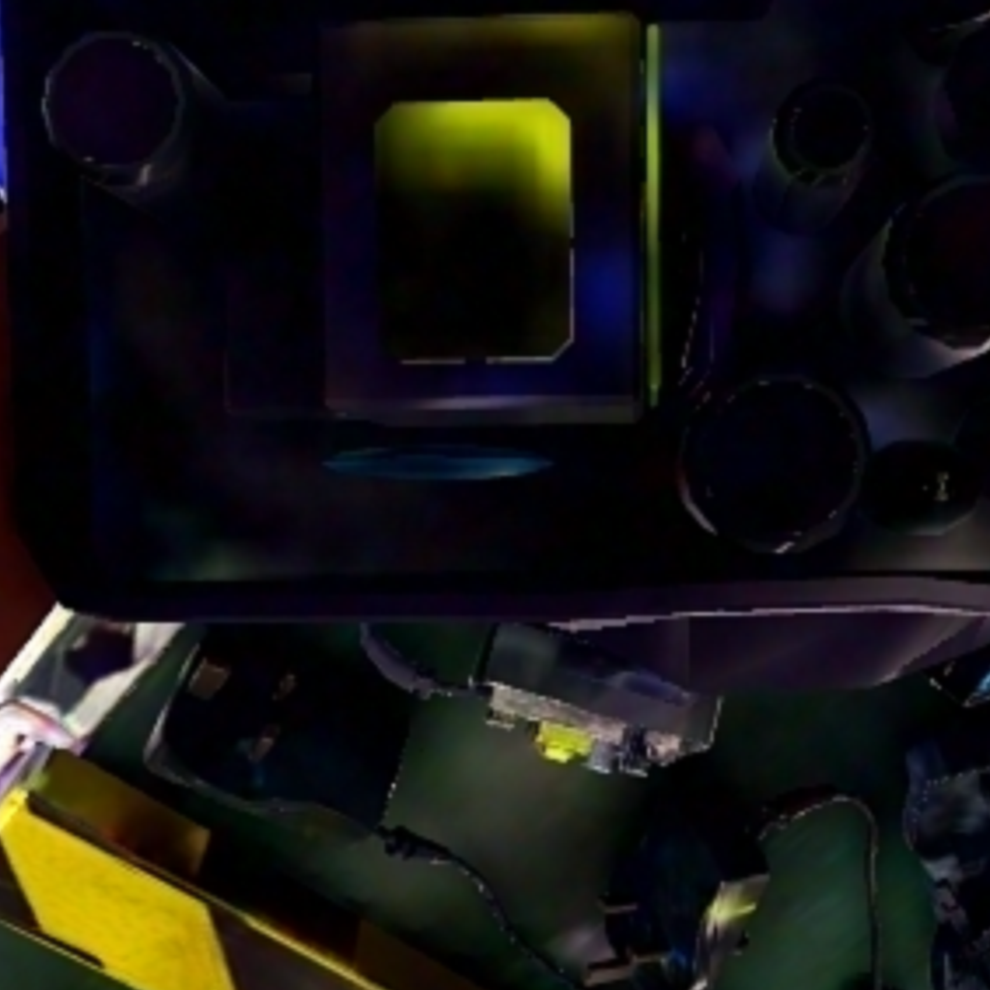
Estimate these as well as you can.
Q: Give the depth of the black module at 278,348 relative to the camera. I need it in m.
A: 0.072 m.
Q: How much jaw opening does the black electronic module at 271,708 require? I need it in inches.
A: 2.8 in.
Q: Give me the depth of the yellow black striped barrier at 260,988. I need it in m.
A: 0.424 m.
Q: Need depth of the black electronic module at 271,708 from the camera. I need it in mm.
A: 371 mm.
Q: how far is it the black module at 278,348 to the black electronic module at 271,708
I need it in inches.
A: 12.3 in.
